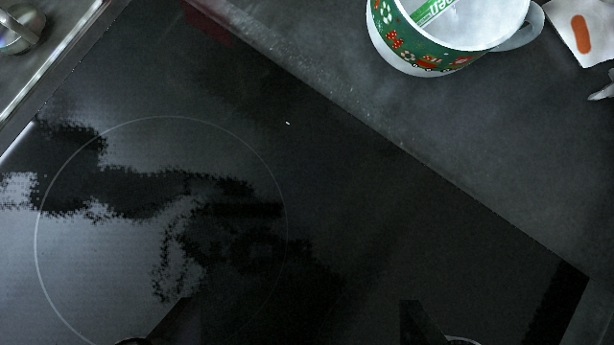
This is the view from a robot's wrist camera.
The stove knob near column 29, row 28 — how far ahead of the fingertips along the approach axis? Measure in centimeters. ~15.5 centimeters.
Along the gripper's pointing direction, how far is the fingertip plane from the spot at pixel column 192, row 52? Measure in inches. ~7.0 inches.
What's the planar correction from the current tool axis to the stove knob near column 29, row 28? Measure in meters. Left: 0.232 meters / up: 0.175 meters.
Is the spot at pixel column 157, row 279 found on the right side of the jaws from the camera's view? No.
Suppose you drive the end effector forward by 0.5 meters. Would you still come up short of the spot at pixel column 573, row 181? No.
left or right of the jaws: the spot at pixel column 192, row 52 Left.
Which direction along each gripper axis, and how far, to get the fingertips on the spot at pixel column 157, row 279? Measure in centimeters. Left: 12.2 centimeters / down: 3.7 centimeters / forward: 13.9 centimeters.
